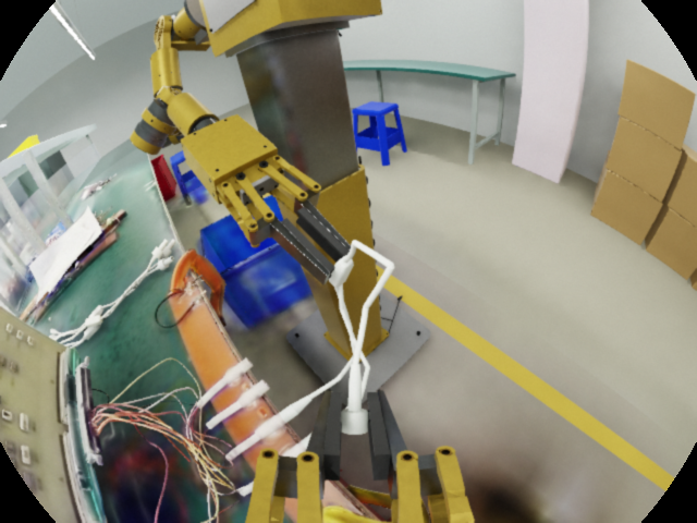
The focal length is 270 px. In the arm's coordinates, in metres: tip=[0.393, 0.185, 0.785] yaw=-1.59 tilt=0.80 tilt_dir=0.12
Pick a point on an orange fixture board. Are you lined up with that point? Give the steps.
Orange fixture board: at (215, 371)
Where the gripper would land, going straight down: (384, 454)
Offset right in the picture ≈ -0.170 m
Offset up in the picture ≈ 0.050 m
Picture right, in the arm's axes = (cos(yaw), sin(yaw)) = (cos(-1.59), sin(-1.59)) = (-0.019, -1.000)
Picture up, in the arm's axes = (-sin(yaw), cos(yaw)) = (1.000, -0.019)
Move = offset right · picture right + offset up · picture up = -0.170 · (-0.019, -1.000) + 0.050 · (1.000, -0.019) = (0.053, 0.169) m
New position = tip + move = (0.393, 0.185) + (0.053, 0.169) = (0.446, 0.354) m
Distance to move = √(0.053² + 0.169²) = 0.177 m
Lined up (within 0.02 m)? 0.177 ≥ 0.02, so no
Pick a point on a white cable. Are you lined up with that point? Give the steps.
White cable: at (361, 247)
Where the gripper would land, going straight down: (384, 454)
Offset right in the picture ≈ 0.014 m (as if seen from straight overhead; perspective puts the point's pixel left of the landing spot)
Offset up in the picture ≈ 0.087 m
Picture right, in the arm's axes = (cos(yaw), sin(yaw)) = (cos(-1.59), sin(-1.59)) = (-0.019, -1.000)
Picture up, in the arm's axes = (-sin(yaw), cos(yaw)) = (1.000, -0.019)
Move = offset right · picture right + offset up · picture up = 0.014 · (-0.019, -1.000) + 0.087 · (1.000, -0.019) = (0.087, -0.016) m
New position = tip + move = (0.393, 0.185) + (0.087, -0.016) = (0.480, 0.169) m
Distance to move = √(0.087² + (-0.016)²) = 0.088 m
Lined up (within 0.02 m)? 0.088 ≥ 0.02, so no
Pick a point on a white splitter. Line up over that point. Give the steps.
White splitter: at (338, 277)
Where the gripper would land, going straight down: (384, 454)
Offset right in the picture ≈ -0.011 m
Offset up in the picture ≈ 0.111 m
Picture right, in the arm's axes = (cos(yaw), sin(yaw)) = (cos(-1.59), sin(-1.59)) = (-0.019, -1.000)
Picture up, in the arm's axes = (-sin(yaw), cos(yaw)) = (1.000, -0.019)
Move = offset right · picture right + offset up · picture up = -0.011 · (-0.019, -1.000) + 0.111 · (1.000, -0.019) = (0.111, 0.009) m
New position = tip + move = (0.393, 0.185) + (0.111, 0.009) = (0.504, 0.194) m
Distance to move = √(0.111² + 0.009²) = 0.111 m
Lined up already (within 0.02 m)? 0.111 ≥ 0.02, so no
